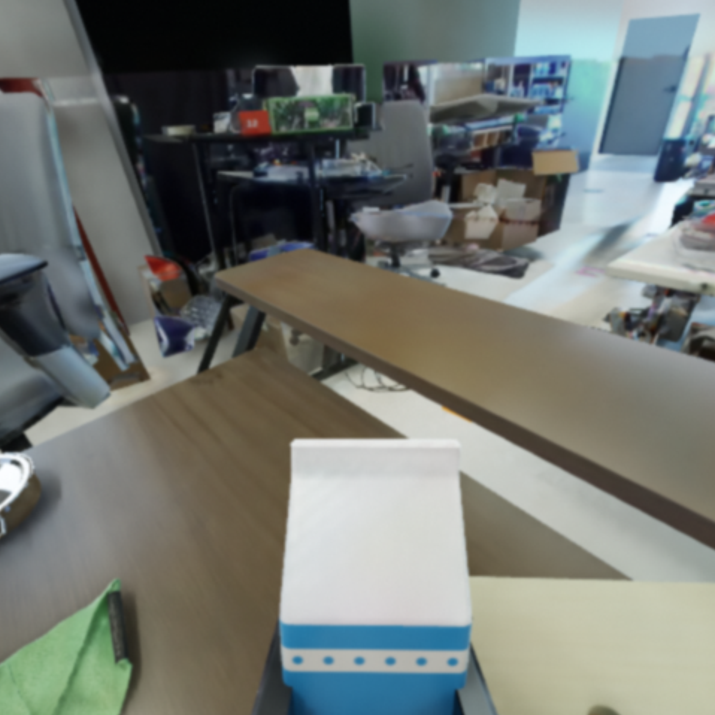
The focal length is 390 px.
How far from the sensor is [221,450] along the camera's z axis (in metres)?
0.41

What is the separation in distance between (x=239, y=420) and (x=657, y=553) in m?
1.11

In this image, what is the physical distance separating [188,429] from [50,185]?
0.83m

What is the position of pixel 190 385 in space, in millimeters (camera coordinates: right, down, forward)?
(-221, 38, 516)

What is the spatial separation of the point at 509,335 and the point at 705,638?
213 mm

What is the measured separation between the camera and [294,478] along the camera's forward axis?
8.8 cm

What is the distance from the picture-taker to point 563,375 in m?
0.27

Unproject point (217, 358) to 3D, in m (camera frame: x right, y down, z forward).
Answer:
(-0.708, 0.011, 1.971)

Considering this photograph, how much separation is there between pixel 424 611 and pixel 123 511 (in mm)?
365

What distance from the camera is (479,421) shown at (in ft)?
0.81

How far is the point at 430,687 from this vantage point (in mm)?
80

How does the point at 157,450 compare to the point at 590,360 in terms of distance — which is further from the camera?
the point at 157,450

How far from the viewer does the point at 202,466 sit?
391 millimetres

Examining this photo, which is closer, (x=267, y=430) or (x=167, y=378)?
(x=267, y=430)

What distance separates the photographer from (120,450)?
0.42 metres

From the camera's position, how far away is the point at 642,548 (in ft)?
3.23

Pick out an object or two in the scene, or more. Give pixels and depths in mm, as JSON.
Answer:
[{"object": "silver pot", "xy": [21, 512], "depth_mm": 343}]

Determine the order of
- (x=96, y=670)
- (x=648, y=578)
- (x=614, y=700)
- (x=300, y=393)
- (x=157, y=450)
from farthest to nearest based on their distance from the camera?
(x=648, y=578), (x=300, y=393), (x=157, y=450), (x=96, y=670), (x=614, y=700)
